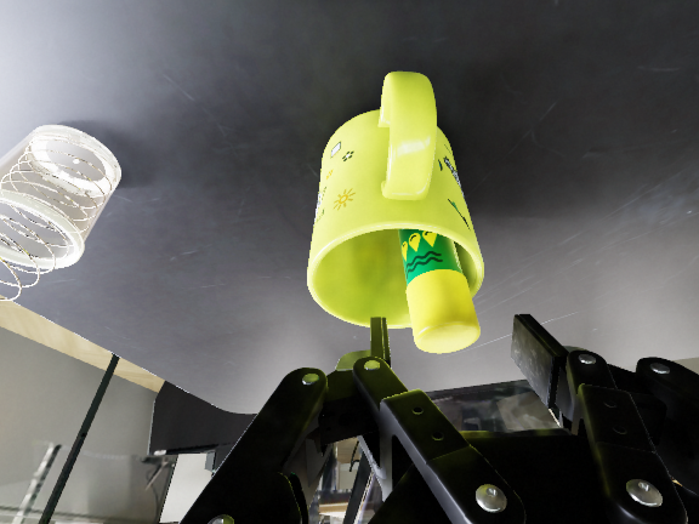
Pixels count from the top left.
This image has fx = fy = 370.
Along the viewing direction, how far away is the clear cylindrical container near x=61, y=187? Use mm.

Approx. 205 mm

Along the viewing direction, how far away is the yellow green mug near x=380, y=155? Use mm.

Approx. 179 mm

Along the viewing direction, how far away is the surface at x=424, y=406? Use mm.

Approx. 88 mm

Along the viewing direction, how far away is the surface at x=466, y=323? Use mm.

Approx. 157 mm

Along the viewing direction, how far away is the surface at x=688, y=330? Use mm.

Approx. 399 mm

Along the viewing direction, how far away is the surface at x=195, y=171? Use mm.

Approx. 250 mm

